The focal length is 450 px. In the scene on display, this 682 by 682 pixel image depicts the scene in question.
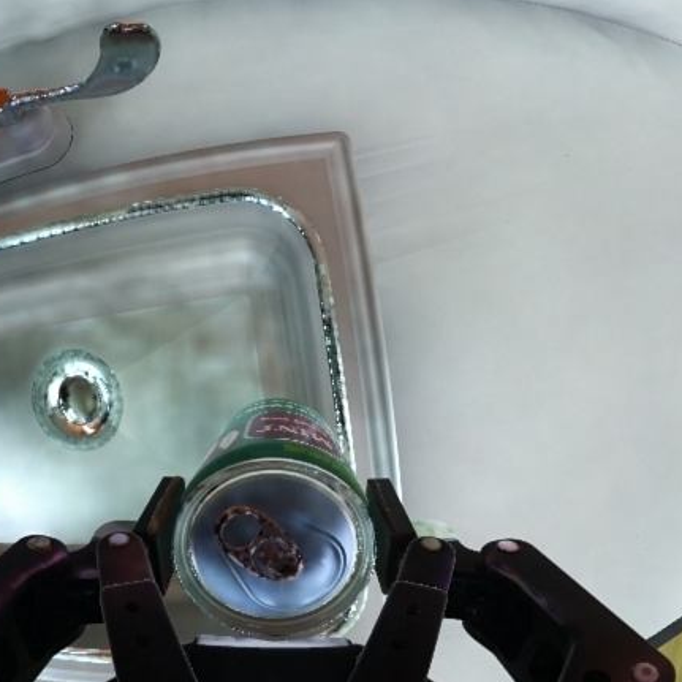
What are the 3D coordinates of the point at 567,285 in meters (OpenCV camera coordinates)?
(0.158, -0.038, 0.283)

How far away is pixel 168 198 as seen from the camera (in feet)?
0.780

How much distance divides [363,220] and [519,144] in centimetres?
13.2

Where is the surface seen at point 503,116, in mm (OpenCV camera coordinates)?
(118, -155, 273)

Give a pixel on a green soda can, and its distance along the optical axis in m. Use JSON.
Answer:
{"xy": [279, 516], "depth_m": 0.106}

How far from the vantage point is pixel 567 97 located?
0.283 m

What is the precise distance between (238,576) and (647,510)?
0.367m

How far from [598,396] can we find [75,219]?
37.2 cm

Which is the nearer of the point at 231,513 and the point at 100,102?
the point at 231,513

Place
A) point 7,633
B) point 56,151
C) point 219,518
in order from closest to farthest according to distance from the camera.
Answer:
point 7,633, point 219,518, point 56,151

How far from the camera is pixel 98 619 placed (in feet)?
0.266

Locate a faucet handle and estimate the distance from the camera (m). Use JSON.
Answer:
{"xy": [127, 51], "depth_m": 0.145}

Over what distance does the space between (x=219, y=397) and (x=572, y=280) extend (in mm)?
285

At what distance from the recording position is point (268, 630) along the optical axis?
0.105m

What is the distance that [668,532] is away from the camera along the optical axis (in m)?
0.315

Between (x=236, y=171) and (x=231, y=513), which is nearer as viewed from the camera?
(x=231, y=513)

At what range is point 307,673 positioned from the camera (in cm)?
6.1

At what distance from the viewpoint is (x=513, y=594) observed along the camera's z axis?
91 millimetres

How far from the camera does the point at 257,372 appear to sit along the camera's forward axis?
0.358 meters
